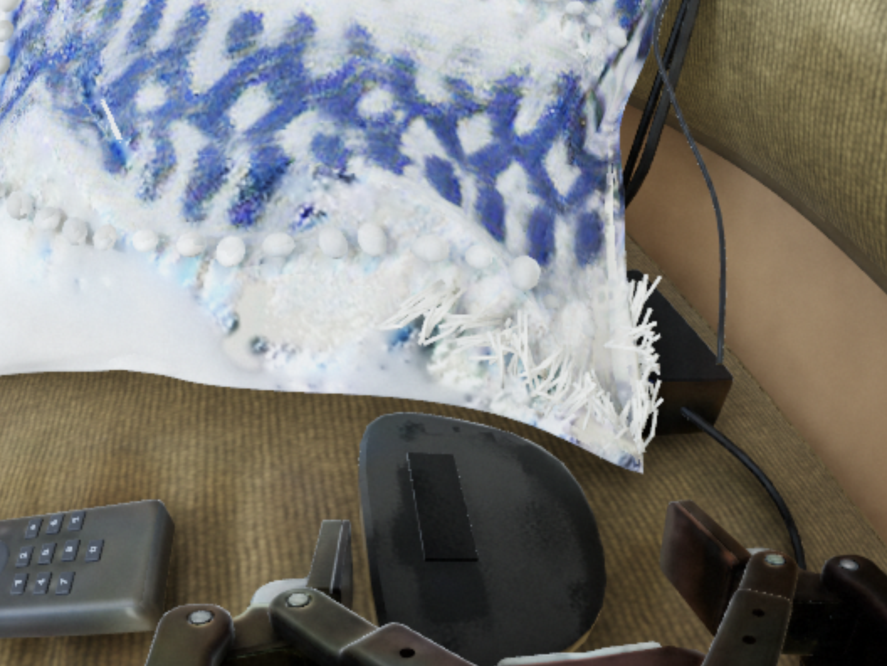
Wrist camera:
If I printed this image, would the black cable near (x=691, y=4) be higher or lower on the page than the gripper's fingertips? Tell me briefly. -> In the image, the black cable near (x=691, y=4) appears higher than the gripper's fingertips.
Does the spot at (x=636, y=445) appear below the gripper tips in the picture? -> No.
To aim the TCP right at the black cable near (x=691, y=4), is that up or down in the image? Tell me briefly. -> Up, in its own frame.
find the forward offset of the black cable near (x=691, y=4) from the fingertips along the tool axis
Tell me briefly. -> The black cable near (x=691, y=4): 11.0 cm.
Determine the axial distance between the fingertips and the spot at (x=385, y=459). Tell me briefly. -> 2.6 cm in the pointing direction.
